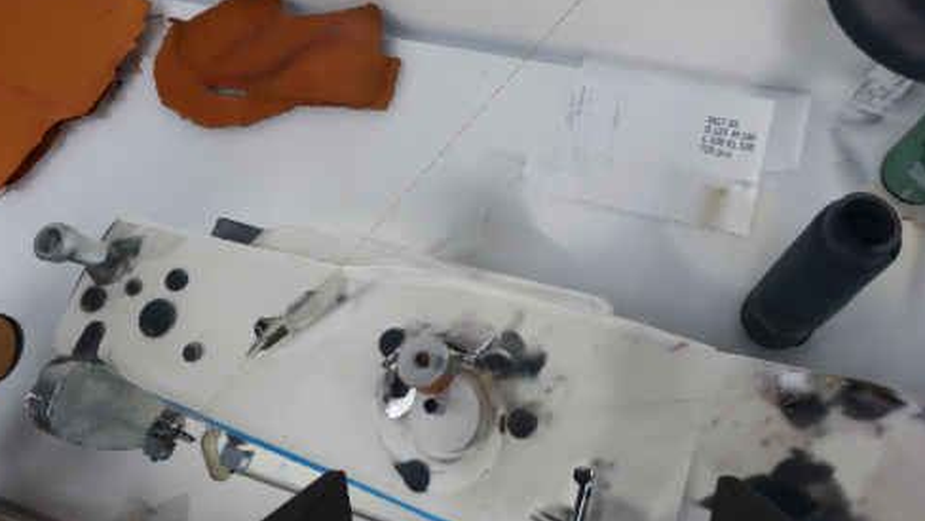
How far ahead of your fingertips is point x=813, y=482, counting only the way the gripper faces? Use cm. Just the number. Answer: 7
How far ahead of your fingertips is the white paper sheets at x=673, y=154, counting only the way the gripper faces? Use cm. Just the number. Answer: 40
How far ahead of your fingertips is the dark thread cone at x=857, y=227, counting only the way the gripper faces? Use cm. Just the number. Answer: 17
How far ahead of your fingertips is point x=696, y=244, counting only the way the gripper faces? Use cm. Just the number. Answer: 35
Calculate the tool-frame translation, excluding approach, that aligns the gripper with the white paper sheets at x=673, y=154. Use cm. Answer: 12 to the right / 3 down
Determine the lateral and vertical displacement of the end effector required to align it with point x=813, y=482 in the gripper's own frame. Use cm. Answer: 10 to the right / 7 down
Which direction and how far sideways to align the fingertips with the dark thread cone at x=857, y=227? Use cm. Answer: 15 to the right
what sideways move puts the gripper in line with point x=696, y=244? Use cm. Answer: 13 to the right
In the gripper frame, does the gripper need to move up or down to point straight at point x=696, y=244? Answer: down
